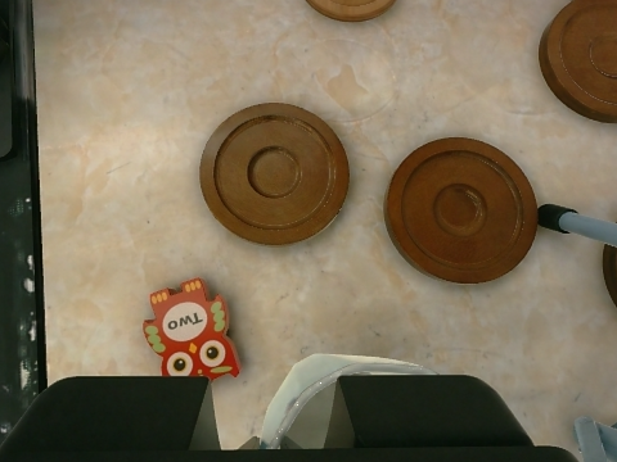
<question>Work out how far the brown coaster @ (252, 195) is from the red owl toy block @ (184, 321).</question>
<answer>approximately 100mm</answer>
<question>which one closer to camera, the red owl toy block @ (184, 321) or the surface at (472, 157)?</question>
<answer>the red owl toy block @ (184, 321)</answer>
<question>Along the viewing direction, how far away is the brown coaster @ (252, 195)?</question>
<answer>approximately 289mm</answer>
<question>Estimate depth: the surface at (370, 54).</question>
<answer>approximately 327mm</answer>
<question>Could you estimate how far the surface at (568, 91) is from the camera?</question>
<answer>approximately 317mm</answer>
